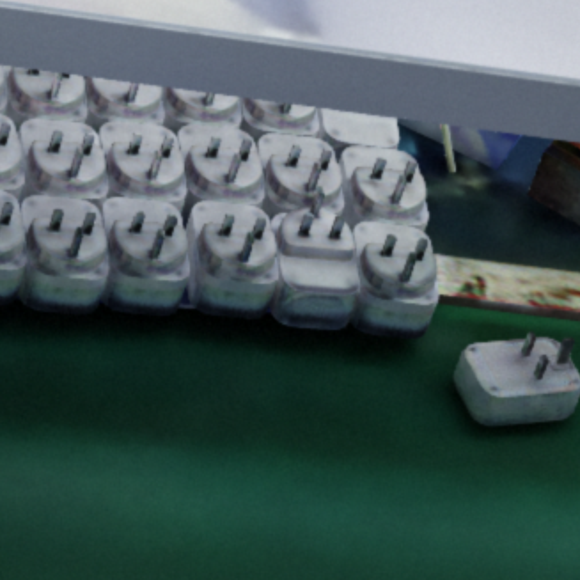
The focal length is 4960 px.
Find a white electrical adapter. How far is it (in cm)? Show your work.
Position in the image: (323, 293)
Opposite edges: (314, 328), (317, 190)
Size in pixels = √((317 - 314)² + (328 - 190)²) = 138 px
Real size ≈ 9.5 cm
Distance = focal length × real size / size in pixels = 4960 × 9.5 / 138 = 341.4 cm
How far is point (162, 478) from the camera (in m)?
3.254
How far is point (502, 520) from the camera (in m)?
3.305
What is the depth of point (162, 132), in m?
3.443
